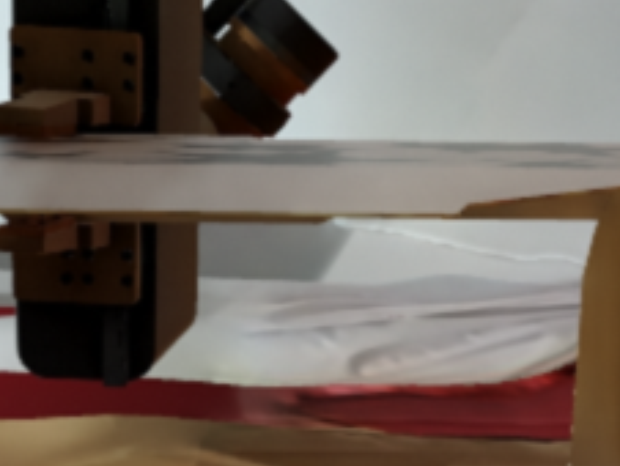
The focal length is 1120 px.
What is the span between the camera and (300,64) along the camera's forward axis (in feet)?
1.829

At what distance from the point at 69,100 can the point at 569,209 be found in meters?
0.142

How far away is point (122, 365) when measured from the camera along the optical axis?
0.370m

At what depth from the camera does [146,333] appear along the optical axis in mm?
373

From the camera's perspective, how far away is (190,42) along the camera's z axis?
423 mm

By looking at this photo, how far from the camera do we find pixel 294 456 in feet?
3.482

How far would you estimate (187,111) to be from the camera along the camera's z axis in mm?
422

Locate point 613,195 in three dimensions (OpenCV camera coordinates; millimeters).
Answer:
(86, -11, 315)

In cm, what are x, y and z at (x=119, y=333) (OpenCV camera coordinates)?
(-6.1, 3.3, 36.9)

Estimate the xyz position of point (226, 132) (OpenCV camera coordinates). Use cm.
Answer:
(-4.0, -4.8, 56.1)

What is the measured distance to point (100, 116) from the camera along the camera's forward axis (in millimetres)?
339

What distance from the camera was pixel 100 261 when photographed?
0.357 meters

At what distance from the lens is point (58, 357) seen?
376mm
